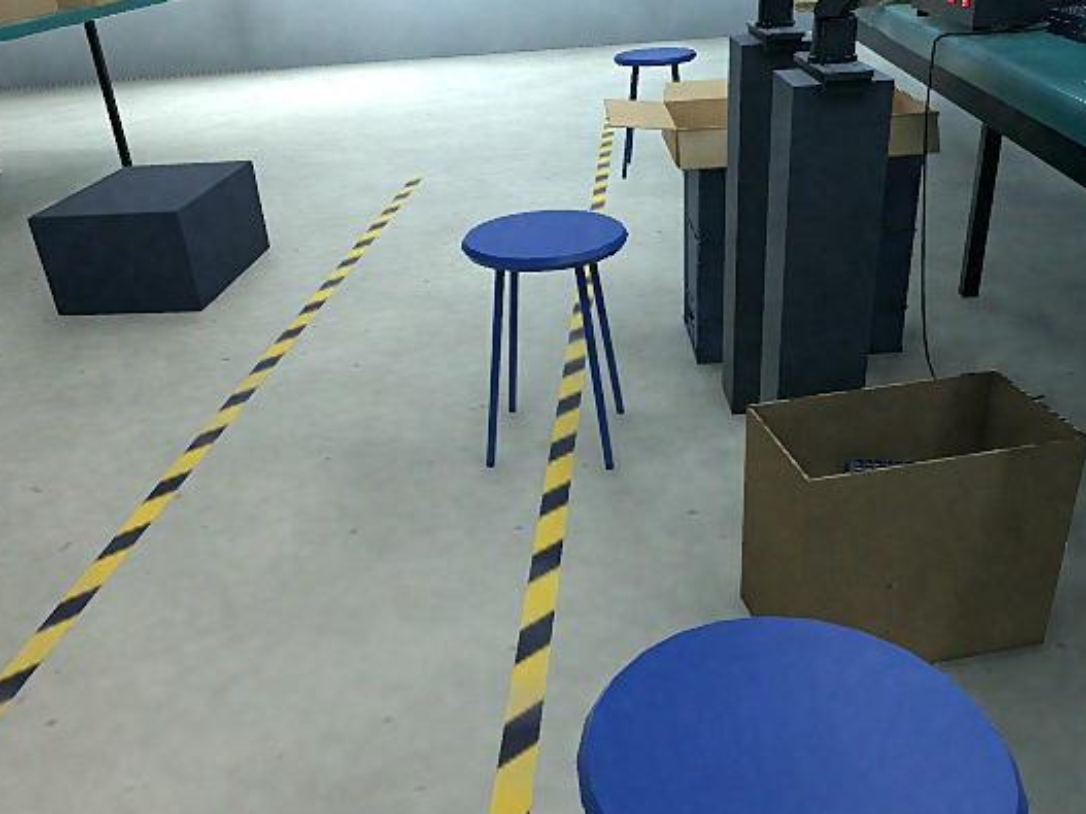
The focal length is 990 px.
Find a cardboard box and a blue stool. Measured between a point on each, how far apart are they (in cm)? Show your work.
Cardboard box: at (981, 444), depth ≈ 150.6 cm
Blue stool: at (485, 242), depth ≈ 182.9 cm
Offset in the image plane ≈ 86.0 cm
Depth offset = 182.9 − 150.6 = 32.3 cm
Distance = √(offset in the image plane² + depth offset²) = √(86.0² + 32.3²) = 91.9 cm
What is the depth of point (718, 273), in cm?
223.1
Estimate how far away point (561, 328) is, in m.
2.590
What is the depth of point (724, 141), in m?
2.060
